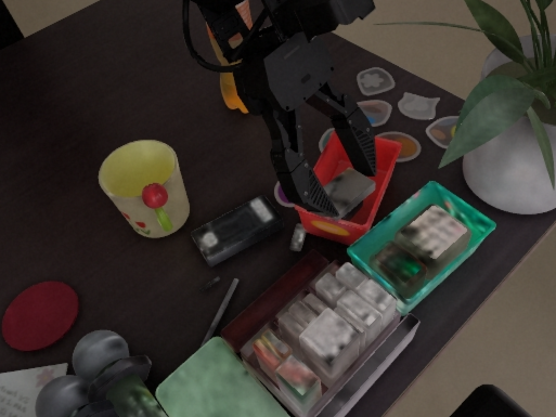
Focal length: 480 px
Please compute the straight-line distance between the small black box at pixel (248, 222) and the pale yellow cup at pixel (163, 202). Report lengths in cm. Number only.
11.9
The gray rectangular block at pixel (357, 186) is how far from the long flat pack at pixel (346, 400)? Report lengths in cm. Number only.
22.4
How much depth separates the long flat pack at pixel (346, 400) from the gray rectangular block at pixel (357, 186)? Report lengths in cm. Number only.
9.6
Does the pale yellow cup at pixel (163, 202) lie beyond 100 centimeters of the camera?
no
Between the spot at (490, 70) and the spot at (431, 209), what's the distance? Report lengths in cm. Number only.
17.8
Work out how far the spot at (317, 354) is from the camera's viewpoint. Report lengths in cm. Number only.
43.6
Depth order question: does the small black box at pixel (248, 222) come after the spot at (361, 4) going away from the camera?
yes
So how far away from us is the spot at (490, 70) in this picture? Report lengths in cm. Number only.
56.7
